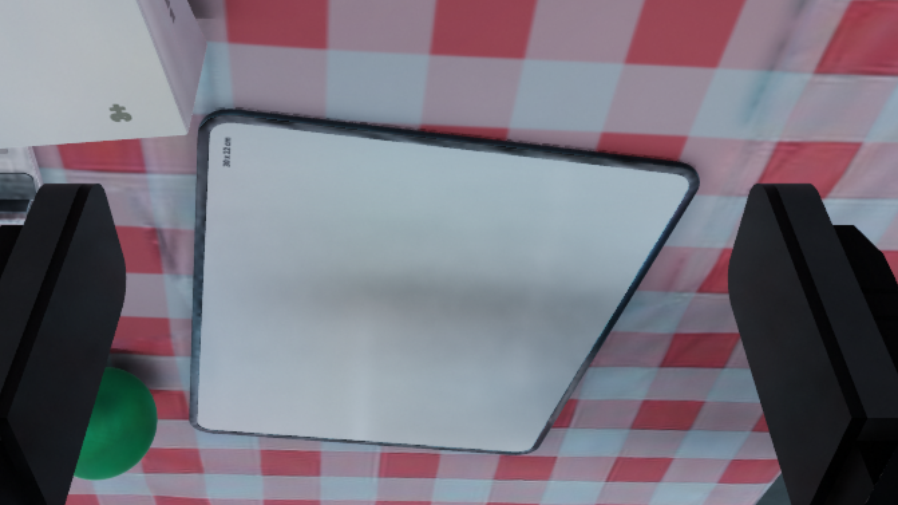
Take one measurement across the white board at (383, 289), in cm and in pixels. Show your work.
True size: about 23.0 cm
Edges: (194, 267), (619, 317)
Size in the image = sqrt((619 - 194)^2 + (317 - 267)^2) = 428 px
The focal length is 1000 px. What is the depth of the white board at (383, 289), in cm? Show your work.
Depth = focal length * true size / size in the image = 1000 * 23.0 / 428 = 53.7 cm
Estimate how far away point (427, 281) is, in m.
0.520
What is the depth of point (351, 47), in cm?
40.3
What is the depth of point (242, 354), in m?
0.572
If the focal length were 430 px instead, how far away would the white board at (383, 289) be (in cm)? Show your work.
Depth = focal length * true size / size in the image = 430 * 23.0 / 428 = 23.1 cm
